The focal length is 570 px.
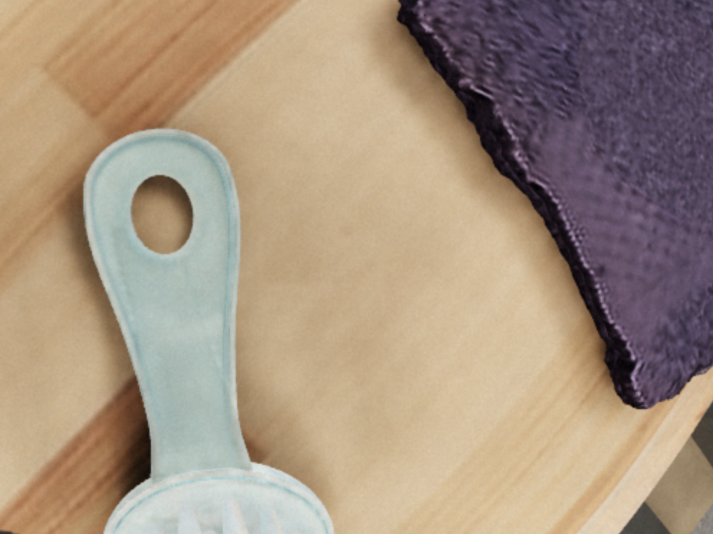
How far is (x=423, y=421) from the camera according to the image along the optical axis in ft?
0.368

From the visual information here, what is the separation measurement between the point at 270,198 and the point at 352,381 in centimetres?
3.9

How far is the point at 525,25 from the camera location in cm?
10.9

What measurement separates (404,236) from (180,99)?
0.052 m

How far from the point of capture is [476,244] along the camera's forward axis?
115 millimetres

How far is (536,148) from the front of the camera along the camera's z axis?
0.109 meters

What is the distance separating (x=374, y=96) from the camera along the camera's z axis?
0.112 meters

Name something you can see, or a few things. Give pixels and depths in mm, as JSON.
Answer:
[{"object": "pale teal brush", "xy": [265, 533], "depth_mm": 84}, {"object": "purple cloth", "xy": [630, 73], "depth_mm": 113}]

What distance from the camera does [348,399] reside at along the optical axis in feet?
0.359

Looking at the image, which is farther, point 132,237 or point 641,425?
point 641,425

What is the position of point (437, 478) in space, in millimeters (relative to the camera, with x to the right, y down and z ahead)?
(18, 44, 112)

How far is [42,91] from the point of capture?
0.100m

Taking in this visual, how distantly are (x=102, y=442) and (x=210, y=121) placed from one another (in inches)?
2.67

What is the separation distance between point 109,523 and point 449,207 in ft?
0.285

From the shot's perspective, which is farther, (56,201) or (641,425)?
(641,425)

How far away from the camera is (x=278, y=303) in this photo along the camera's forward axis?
0.108 m

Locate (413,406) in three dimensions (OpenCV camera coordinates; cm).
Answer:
(1.2, 2.8, 11.2)
